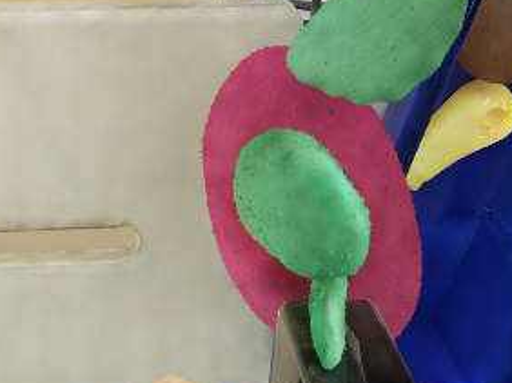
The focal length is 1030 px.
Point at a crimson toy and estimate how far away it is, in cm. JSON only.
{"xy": [269, 206], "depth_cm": 14.0}
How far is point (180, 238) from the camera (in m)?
0.326
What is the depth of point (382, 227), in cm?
18.1
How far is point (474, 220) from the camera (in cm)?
45.6
